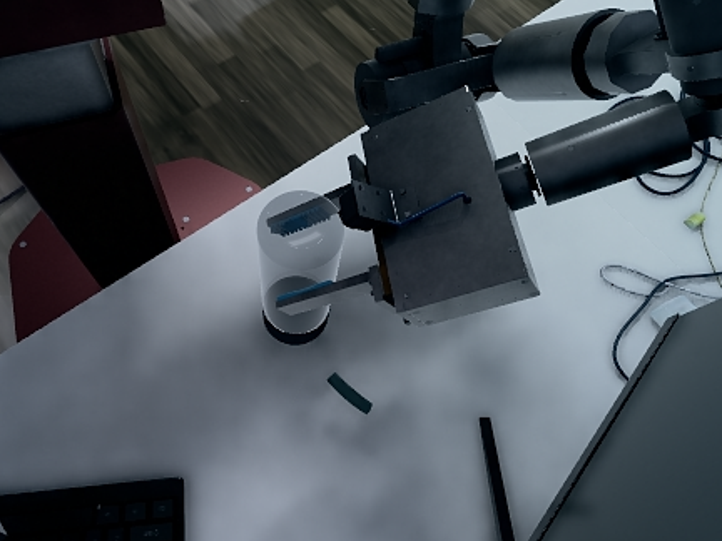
### Is it more than 24 cm from the camera to point x=612, y=141? True or false?
True

### Which is farther from the spot the photo was taken from, point x=502, y=121 or point x=333, y=9?
Point x=333, y=9

### Is the camera closer to point x=216, y=451 than to point x=208, y=209? True or false?
True

### For this photo, is point x=193, y=211 or point x=373, y=89 closer to the camera?
Point x=373, y=89

